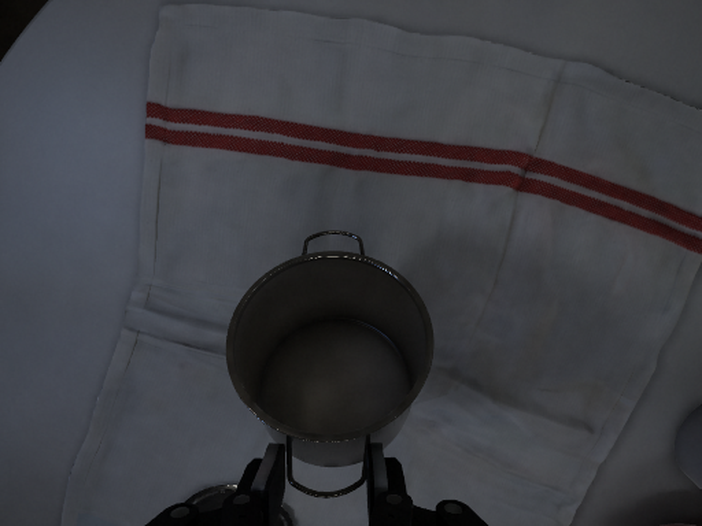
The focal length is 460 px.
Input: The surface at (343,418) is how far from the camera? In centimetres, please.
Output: 25.8 centimetres
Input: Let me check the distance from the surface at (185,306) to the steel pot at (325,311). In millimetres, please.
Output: 112 millimetres
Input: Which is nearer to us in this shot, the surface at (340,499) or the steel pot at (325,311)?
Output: the steel pot at (325,311)
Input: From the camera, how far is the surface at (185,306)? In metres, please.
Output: 0.332 metres
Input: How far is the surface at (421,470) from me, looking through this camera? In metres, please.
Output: 0.369 metres
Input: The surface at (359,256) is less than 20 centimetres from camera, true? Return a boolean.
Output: false
